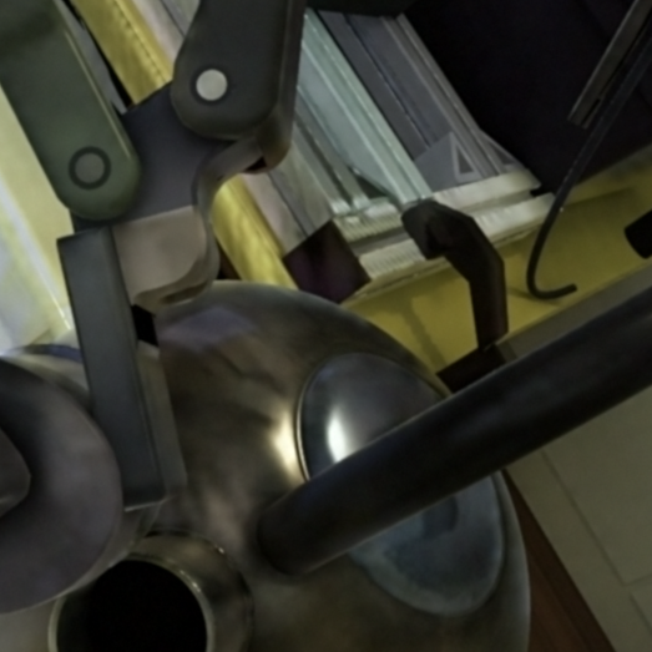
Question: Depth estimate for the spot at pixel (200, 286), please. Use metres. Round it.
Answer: 0.15

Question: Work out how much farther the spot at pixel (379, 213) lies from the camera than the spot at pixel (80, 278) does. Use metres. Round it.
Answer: 0.45

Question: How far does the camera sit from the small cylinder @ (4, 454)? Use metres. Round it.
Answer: 0.12

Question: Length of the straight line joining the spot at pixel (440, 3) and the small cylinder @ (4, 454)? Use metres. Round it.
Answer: 0.72

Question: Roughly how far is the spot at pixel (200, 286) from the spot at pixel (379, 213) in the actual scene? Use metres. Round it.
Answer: 0.44

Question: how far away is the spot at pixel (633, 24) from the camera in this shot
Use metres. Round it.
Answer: 0.58

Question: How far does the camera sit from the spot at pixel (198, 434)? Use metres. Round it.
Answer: 0.27

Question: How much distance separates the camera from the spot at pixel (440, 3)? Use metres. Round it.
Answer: 0.79

